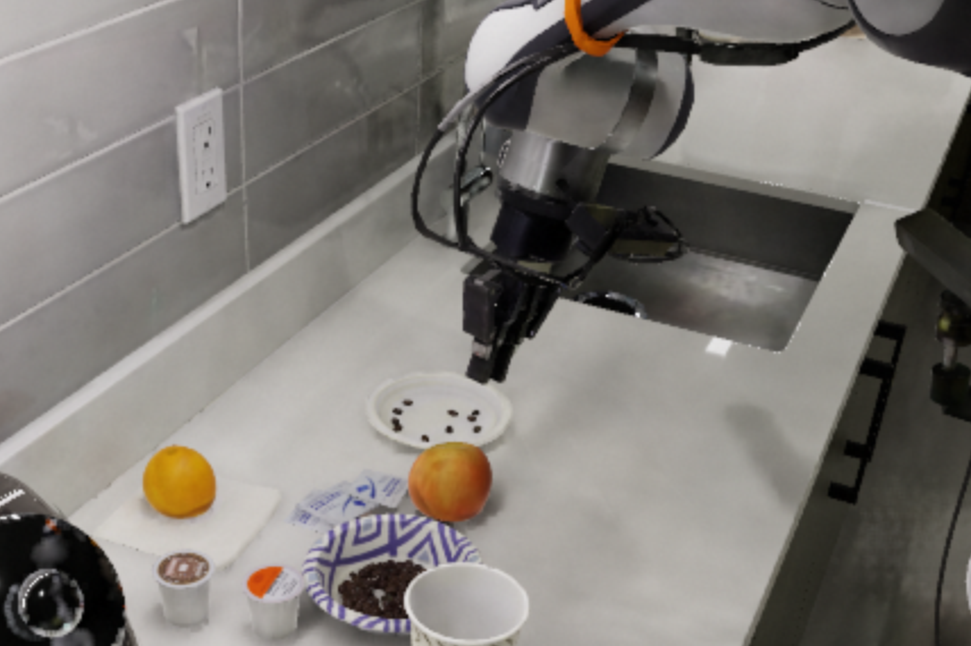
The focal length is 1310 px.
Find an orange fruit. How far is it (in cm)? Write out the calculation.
Pixel: (182, 490)
Endpoints: (142, 481), (214, 481)
Size in pixels = 214 - 142 = 72 px
Physical size: about 6.3 cm
Depth = focal length * physical size / size in pixels = 1310 * 6.3 / 72 = 114.6 cm
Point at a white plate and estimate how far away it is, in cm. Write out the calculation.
Pixel: (493, 404)
Endpoints: (365, 410), (512, 410)
Size in pixels = 512 - 365 = 147 px
Physical size: about 15.1 cm
Depth = focal length * physical size / size in pixels = 1310 * 15.1 / 147 = 134.6 cm
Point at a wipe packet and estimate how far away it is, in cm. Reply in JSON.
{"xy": [334, 513], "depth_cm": 118.8}
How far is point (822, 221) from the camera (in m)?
1.941
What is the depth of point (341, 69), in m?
1.452
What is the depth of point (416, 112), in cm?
166.1
